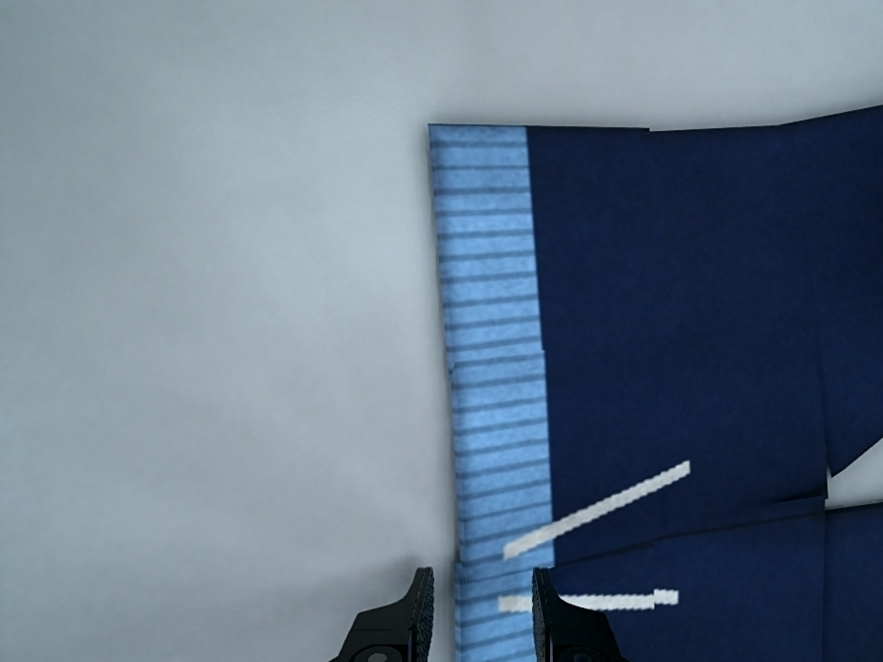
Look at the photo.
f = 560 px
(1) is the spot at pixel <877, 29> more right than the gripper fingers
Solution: Yep.
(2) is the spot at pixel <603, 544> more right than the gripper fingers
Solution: Yep.
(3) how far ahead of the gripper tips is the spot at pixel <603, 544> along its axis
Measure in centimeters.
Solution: 2.5
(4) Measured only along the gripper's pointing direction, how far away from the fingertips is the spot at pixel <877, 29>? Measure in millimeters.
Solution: 70
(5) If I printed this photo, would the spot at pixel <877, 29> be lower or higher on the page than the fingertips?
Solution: Higher.
